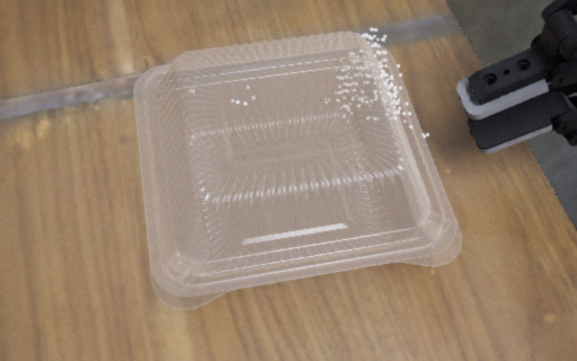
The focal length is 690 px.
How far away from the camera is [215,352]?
1.087 feet

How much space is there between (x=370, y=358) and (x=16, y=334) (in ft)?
0.562

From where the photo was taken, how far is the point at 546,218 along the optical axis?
37.7cm

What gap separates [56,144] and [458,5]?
1.719ft

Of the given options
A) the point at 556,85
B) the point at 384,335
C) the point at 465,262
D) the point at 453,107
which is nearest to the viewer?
the point at 556,85

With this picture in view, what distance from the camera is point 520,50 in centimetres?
86.5

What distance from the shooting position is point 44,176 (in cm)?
38.5

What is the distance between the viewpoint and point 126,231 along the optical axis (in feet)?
1.203

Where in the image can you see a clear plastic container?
(227, 200)

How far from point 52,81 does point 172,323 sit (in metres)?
0.179

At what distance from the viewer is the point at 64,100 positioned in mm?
415

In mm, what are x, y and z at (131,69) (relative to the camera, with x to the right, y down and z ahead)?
(-98, -69, 430)

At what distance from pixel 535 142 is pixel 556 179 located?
0.155m

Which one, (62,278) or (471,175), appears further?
(471,175)

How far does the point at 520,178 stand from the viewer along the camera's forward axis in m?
0.391

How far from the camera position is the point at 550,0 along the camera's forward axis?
803 mm

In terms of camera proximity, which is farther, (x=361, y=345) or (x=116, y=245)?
(x=116, y=245)

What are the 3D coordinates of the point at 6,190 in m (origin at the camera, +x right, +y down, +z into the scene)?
(-0.155, 0.005, 0.379)
